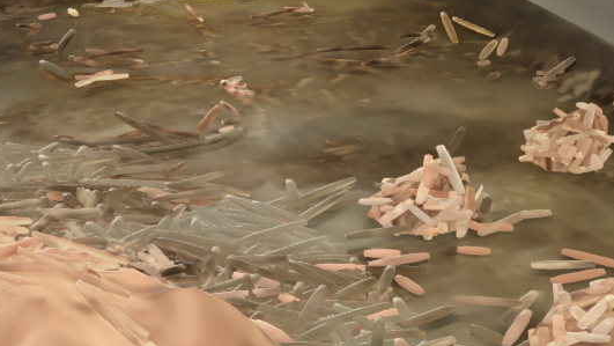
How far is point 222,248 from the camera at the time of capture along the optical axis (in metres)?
0.415

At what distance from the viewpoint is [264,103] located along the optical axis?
1.800ft

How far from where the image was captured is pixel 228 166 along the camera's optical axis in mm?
486

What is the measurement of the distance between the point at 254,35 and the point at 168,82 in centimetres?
7.9

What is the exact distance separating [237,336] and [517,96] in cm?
26.0

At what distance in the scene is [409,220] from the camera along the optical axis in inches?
17.04

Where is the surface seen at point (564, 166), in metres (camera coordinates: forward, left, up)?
(0.486, -0.095, 0.003)

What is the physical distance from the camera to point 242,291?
38.6cm

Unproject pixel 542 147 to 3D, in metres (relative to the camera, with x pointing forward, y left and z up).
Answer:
(0.482, -0.086, 0.009)

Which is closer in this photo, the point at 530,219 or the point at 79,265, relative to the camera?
the point at 79,265

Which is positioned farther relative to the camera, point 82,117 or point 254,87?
point 254,87

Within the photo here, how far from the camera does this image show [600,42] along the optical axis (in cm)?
58.2

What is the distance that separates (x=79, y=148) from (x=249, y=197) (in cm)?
7.9

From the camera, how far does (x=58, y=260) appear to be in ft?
1.054

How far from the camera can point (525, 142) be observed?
0.514 m

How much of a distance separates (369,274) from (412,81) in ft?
0.624

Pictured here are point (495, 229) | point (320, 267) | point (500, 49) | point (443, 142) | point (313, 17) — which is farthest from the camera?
point (313, 17)

